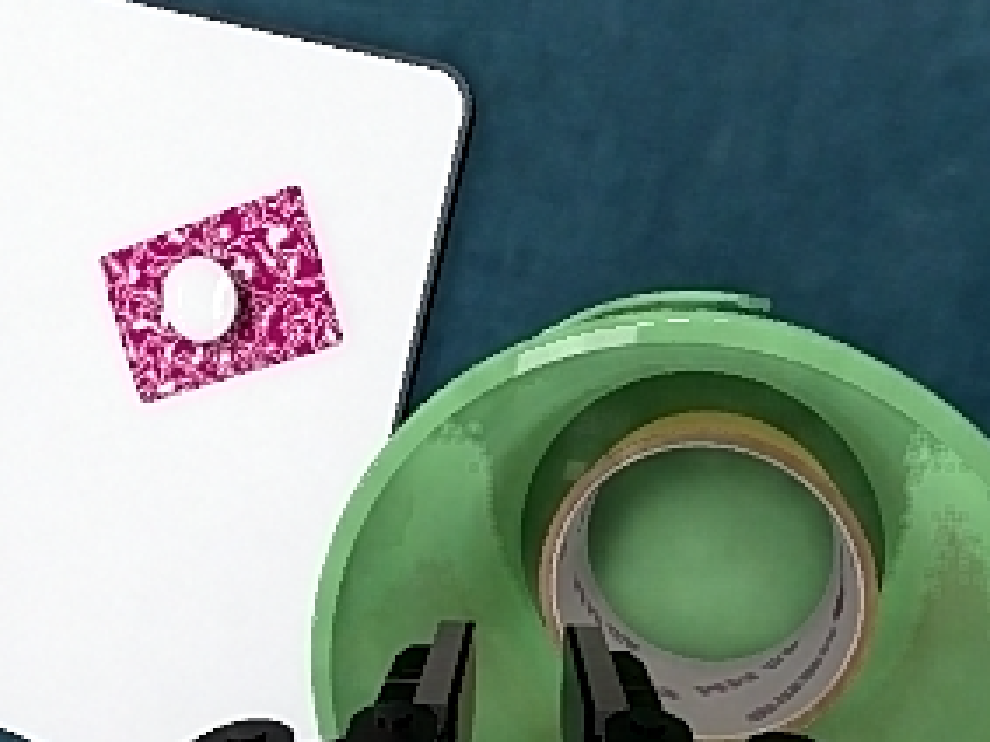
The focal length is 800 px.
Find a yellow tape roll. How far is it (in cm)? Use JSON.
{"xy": [827, 635], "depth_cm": 22.6}
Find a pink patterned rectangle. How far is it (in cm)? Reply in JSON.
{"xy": [278, 246], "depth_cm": 27.6}
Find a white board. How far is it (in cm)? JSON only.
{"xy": [50, 530], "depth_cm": 31.7}
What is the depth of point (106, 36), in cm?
28.4
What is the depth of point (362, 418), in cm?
27.9
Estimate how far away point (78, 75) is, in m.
0.288
